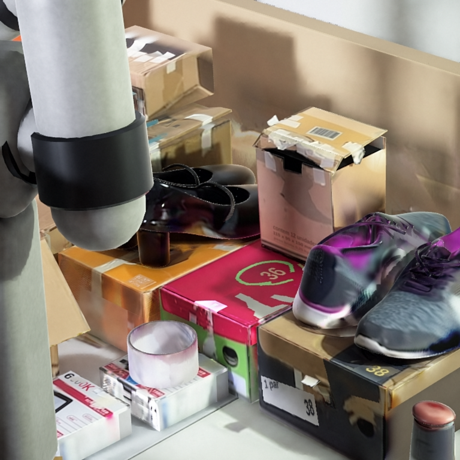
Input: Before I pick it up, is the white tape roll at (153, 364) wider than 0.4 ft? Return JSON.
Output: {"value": false}
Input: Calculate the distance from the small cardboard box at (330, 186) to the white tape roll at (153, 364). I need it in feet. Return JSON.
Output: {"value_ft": 0.9}
